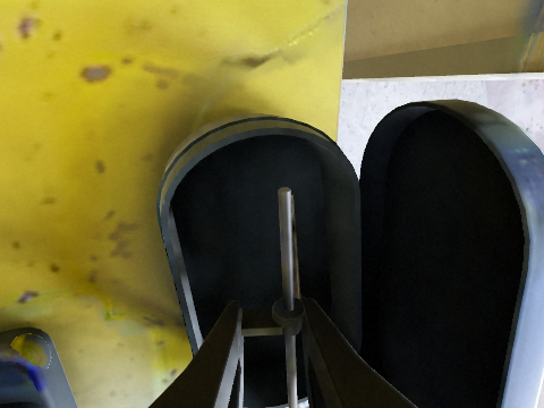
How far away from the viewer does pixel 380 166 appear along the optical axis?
11.4 centimetres

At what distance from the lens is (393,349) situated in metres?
0.123

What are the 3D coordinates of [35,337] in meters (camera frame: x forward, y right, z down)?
(0.120, -0.079, 0.044)

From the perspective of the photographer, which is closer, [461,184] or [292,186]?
[461,184]

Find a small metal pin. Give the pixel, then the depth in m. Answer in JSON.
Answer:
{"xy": [283, 311], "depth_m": 0.100}

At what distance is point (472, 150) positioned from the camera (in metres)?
0.079

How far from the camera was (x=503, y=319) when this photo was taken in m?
0.076

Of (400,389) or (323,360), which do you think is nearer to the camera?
(323,360)

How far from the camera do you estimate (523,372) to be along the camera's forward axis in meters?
0.067

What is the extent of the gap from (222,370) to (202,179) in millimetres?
71

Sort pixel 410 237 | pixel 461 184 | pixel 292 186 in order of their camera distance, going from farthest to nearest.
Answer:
pixel 292 186, pixel 410 237, pixel 461 184

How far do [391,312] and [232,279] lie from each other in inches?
2.28

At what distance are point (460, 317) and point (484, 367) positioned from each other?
11 mm

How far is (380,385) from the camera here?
6.2 centimetres

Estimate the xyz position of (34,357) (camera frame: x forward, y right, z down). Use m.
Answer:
(0.117, -0.077, 0.050)

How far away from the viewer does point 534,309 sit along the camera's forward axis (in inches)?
2.47

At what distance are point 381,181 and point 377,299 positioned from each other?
43 millimetres

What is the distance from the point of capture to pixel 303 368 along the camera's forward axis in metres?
0.145
